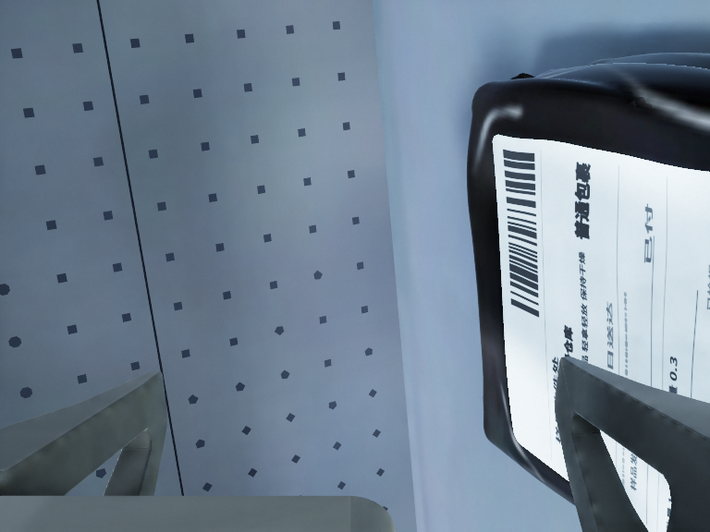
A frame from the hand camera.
From the look of it, the surface at (235, 227) is 41cm from the camera.
Checking the surface at (532, 237) against the surface at (140, 150), the one with less depth is the surface at (532, 237).
In the real scene, the surface at (614, 132) and the surface at (203, 250) are separated by 25cm, point to point.
Along the camera's viewing axis, the surface at (203, 250) is 40cm out.
Between the surface at (614, 132) and the surface at (170, 390), the one that lies farther from the camera is the surface at (170, 390).
The surface at (633, 209) has a depth from the camera of 20cm.
